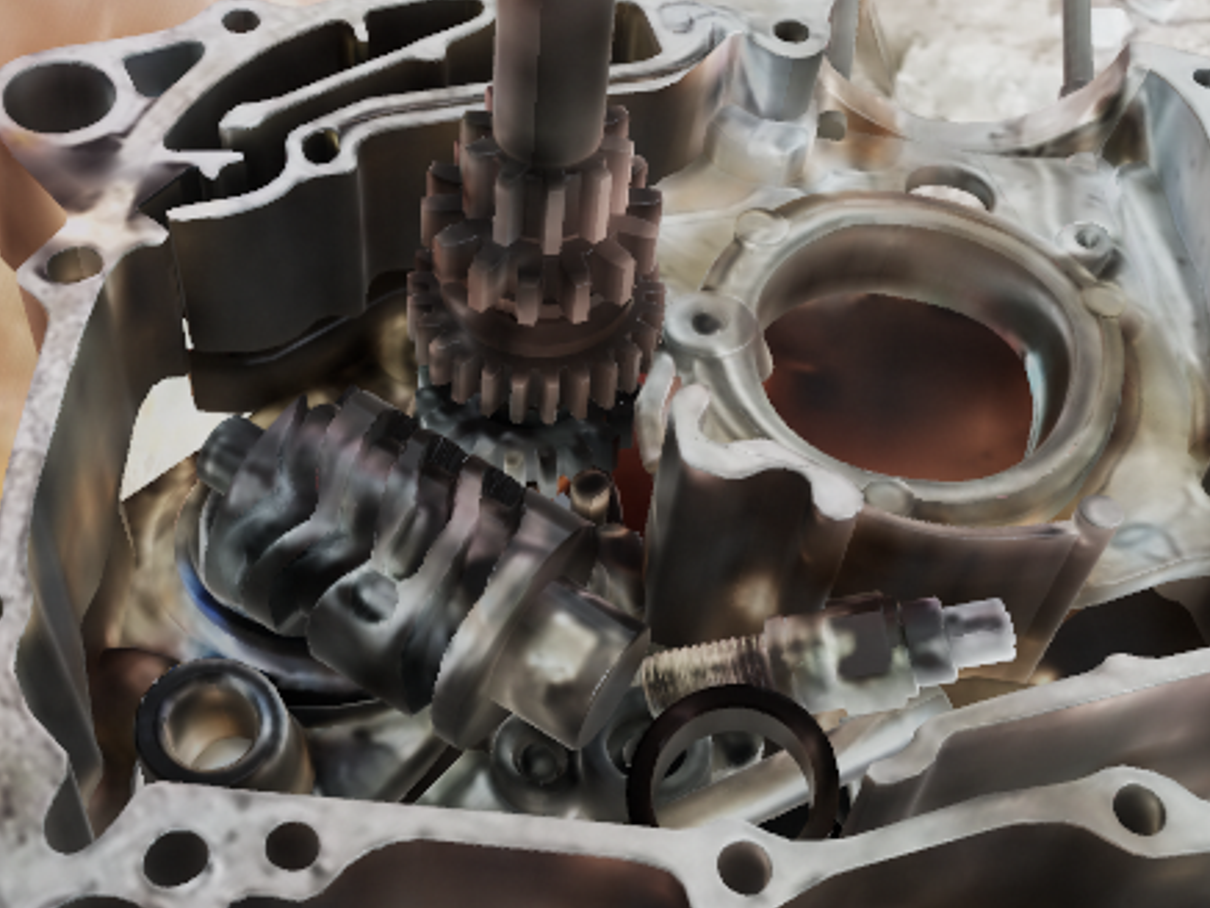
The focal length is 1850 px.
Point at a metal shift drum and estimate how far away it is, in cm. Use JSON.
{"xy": [405, 588], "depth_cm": 27.2}
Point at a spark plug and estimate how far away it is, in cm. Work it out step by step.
Location: (823, 649)
Edges: (645, 693), (1013, 626)
Size in the image = sqrt((1013 - 645)**2 + (693 - 626)**2) = 374 px
Actual size ~ 5.8 cm
Distance from the camera = focal length * actual size / size in the image = 1850 * 5.8 / 374 = 28.7 cm
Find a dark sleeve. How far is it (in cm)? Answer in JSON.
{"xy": [773, 718], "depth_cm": 26.9}
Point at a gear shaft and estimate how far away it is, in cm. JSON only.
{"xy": [508, 209], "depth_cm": 28.1}
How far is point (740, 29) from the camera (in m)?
0.344
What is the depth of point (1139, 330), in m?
0.338
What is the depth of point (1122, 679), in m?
0.261
